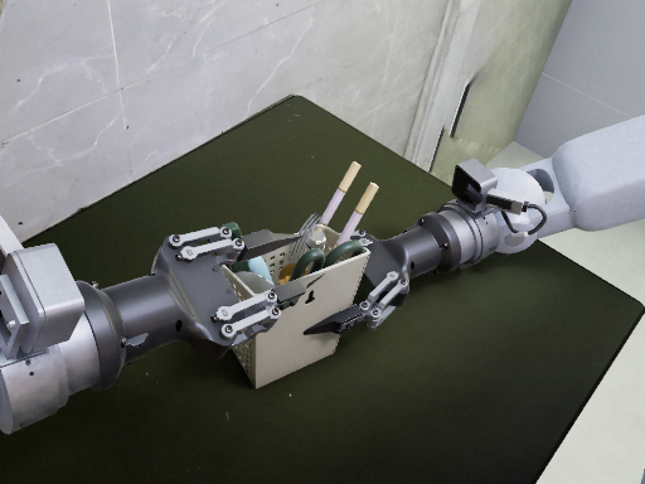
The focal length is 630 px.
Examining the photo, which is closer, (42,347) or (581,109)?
(42,347)

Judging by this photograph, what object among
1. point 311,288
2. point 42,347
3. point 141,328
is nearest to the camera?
point 42,347

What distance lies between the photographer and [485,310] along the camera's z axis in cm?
74.8

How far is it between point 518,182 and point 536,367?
0.21 m

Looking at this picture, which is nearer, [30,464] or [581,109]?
[30,464]

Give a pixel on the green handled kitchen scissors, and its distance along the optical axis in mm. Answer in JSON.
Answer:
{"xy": [323, 262], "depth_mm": 535}

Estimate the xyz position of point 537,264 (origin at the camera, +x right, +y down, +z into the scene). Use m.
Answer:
(0.278, 0.028, 0.810)

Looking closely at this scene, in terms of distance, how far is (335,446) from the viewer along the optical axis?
61.1 cm

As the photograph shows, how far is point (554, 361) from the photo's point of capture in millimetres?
709

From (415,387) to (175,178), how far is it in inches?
16.56

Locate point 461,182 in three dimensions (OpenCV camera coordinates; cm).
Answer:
(14.7, -6.3, 66.4)

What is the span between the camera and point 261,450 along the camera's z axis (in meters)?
0.60

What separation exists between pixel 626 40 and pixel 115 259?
5.508 ft

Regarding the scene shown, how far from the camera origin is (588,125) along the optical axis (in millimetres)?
2032

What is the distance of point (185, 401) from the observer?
626 millimetres

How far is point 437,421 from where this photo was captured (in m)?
0.64

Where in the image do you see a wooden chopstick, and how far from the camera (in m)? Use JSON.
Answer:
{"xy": [348, 233], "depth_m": 0.578}

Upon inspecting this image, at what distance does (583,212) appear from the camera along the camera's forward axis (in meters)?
0.68

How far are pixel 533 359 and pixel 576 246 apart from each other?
1328 millimetres
